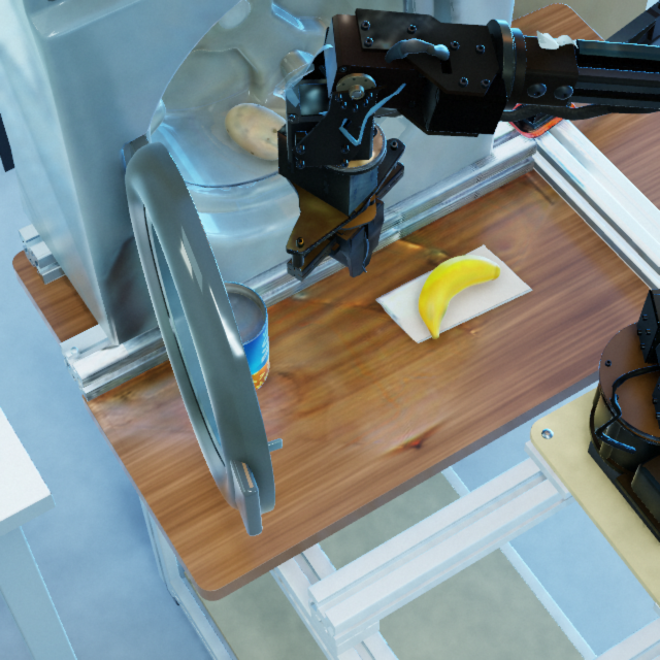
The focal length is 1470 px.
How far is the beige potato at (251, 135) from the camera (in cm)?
122.5
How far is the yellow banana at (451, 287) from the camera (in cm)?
130.1
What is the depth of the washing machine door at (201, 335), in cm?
92.7
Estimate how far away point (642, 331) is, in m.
1.039
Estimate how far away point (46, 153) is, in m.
1.050
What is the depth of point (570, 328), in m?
1.239
